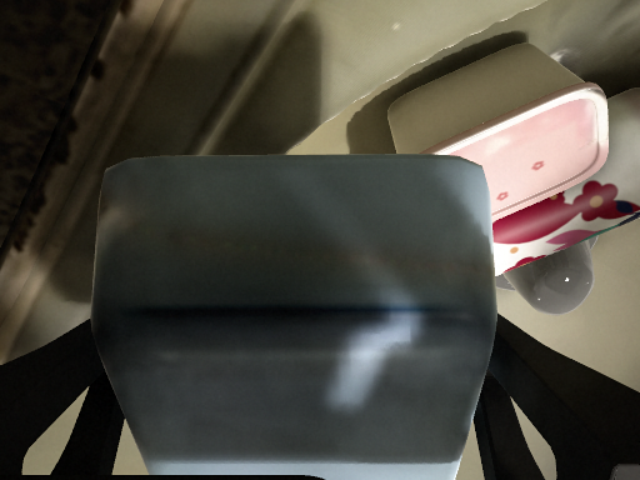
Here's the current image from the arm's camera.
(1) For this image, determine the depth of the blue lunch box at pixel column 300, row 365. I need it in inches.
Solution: 5.3 in.
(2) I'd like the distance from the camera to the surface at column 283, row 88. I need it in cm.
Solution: 20.0 cm.
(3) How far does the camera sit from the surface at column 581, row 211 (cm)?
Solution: 39.8 cm.
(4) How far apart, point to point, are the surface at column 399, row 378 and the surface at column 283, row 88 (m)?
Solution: 0.095 m.
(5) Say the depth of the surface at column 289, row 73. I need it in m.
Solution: 0.196 m.
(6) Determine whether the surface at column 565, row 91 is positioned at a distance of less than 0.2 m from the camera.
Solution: Nope.
